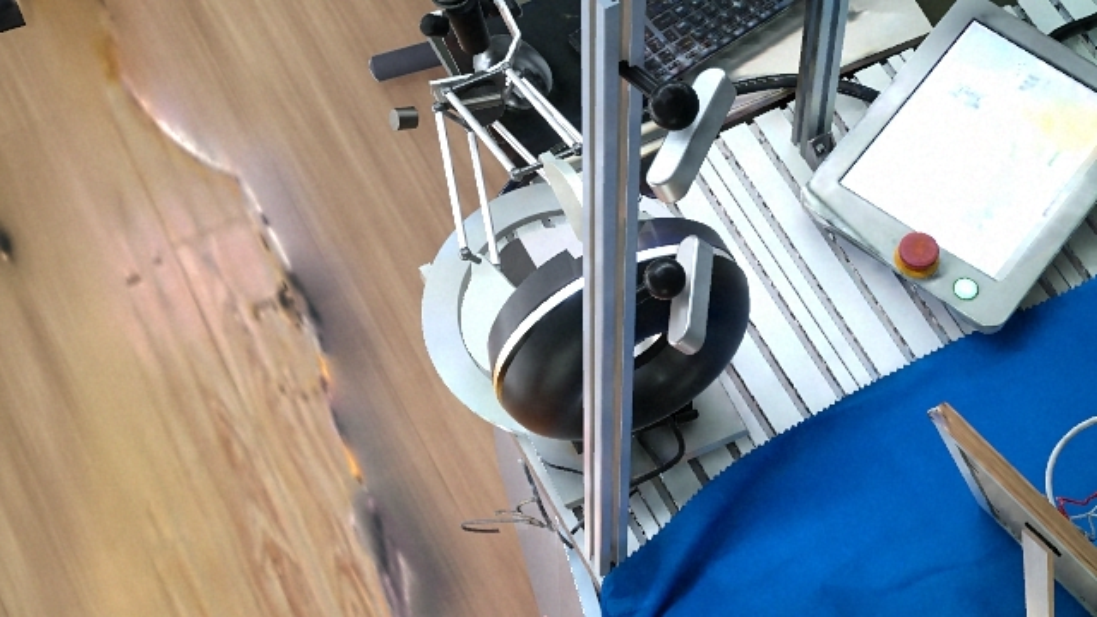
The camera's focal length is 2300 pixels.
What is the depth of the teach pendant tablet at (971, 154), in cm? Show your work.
Physical size ≈ 24.0 cm
Edges: (884, 89), (1074, 232)
Apparent size = sqrt((1074 - 884)^2 + (232 - 89)^2) = 238 px
Depth = focal length * physical size / apparent size = 2300 * 24.0 / 238 = 231.9 cm
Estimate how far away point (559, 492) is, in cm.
214.7
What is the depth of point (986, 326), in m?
2.189
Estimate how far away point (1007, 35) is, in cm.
234.5
